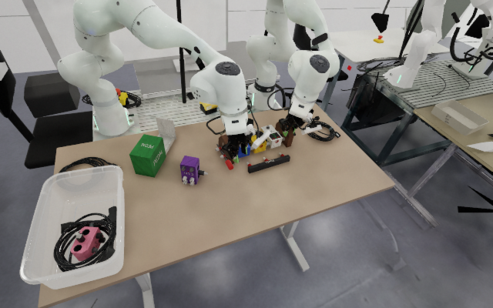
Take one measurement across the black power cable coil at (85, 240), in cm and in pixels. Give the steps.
Actual span ~ 16.4 cm
Opposite edges: (54, 250), (114, 232)
Span in the image = sqrt((114 - 54)**2 + (250 - 232)**2) = 63 px
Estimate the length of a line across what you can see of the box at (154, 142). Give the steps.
Actual span ~ 24.6 cm
Opposite edges: (137, 173), (168, 119)
Span in the image = sqrt((168 - 137)**2 + (173 - 119)**2) = 62 px
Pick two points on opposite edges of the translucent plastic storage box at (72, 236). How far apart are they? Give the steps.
Actual span ~ 33.1 cm
Opposite edges: (72, 170), (72, 285)
Span in the image = 285 - 170 = 115 px
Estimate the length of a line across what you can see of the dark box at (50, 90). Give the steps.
Actual span ~ 23.8 cm
Opposite edges: (47, 73), (55, 113)
Span in the image = sqrt((55 - 47)**2 + (113 - 73)**2) = 41 px
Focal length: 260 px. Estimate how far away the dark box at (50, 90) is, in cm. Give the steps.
Distance = focal length * actual span / span in the image = 260 * 23.8 / 41 = 150.9 cm
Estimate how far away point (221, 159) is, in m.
1.045
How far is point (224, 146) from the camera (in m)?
0.867
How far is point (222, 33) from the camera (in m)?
1.651
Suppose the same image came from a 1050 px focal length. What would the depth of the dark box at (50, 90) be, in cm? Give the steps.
Distance = focal length * actual span / span in the image = 1050 * 23.8 / 41 = 609.5 cm
